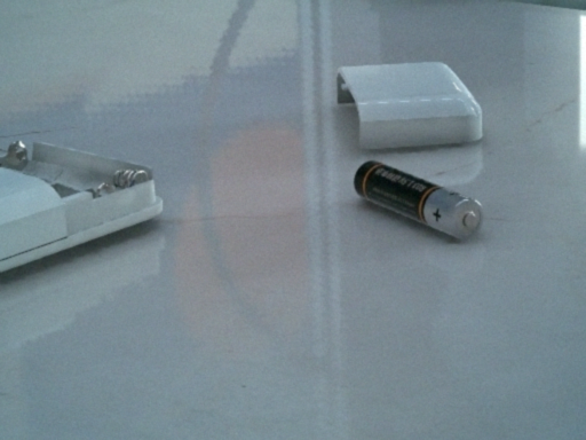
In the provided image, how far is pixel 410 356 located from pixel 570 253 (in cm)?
7.3

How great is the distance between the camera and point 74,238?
1.505 ft

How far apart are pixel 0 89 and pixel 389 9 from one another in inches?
6.58

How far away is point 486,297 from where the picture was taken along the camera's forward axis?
1.387 ft

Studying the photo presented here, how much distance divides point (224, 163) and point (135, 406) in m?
0.17

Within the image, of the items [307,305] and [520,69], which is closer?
[307,305]

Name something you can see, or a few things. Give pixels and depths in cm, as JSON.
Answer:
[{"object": "white remote control", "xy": [77, 185], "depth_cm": 49.6}]

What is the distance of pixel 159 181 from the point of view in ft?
1.70

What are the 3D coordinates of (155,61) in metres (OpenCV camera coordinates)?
(-0.048, -0.055, 0.657)

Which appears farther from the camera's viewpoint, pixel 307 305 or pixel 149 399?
pixel 307 305

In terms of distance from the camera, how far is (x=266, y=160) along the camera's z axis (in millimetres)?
534

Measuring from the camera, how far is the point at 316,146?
1.792 feet

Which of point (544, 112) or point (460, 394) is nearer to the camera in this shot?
point (460, 394)

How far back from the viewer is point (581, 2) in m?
0.73

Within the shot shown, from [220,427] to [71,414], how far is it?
3.1 centimetres

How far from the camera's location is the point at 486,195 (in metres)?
0.49

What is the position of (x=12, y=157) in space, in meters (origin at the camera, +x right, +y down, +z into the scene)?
(-0.074, -0.017, 0.505)

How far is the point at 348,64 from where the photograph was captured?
64.0cm
